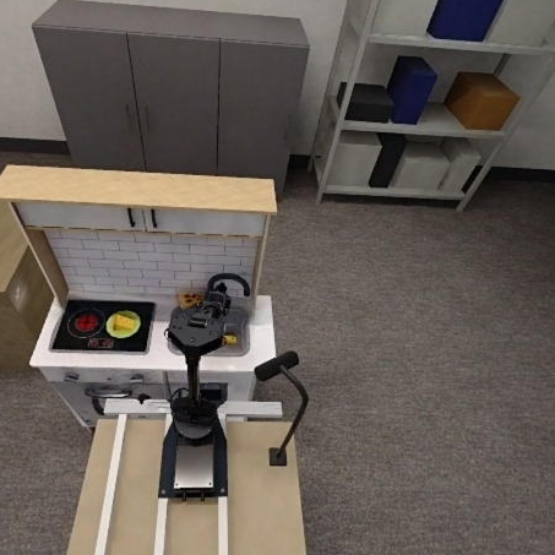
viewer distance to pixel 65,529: 3.6 feet
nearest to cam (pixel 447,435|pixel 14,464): pixel 14,464
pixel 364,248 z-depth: 7.7 feet
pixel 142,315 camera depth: 3.5 feet
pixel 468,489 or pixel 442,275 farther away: pixel 442,275
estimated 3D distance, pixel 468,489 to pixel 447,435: 0.7 feet
